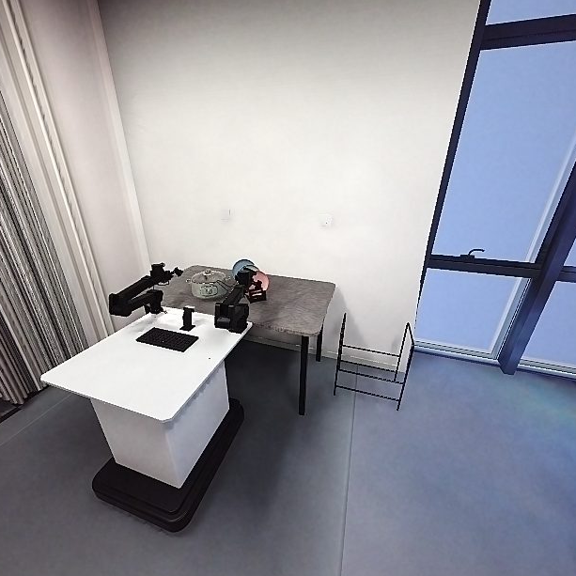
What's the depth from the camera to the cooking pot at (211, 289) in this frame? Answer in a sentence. The camera is 5.6 feet from the cooking pot at (211, 289).
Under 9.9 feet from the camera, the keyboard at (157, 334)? yes
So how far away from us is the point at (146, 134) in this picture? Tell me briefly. Estimated at 6.9 feet.
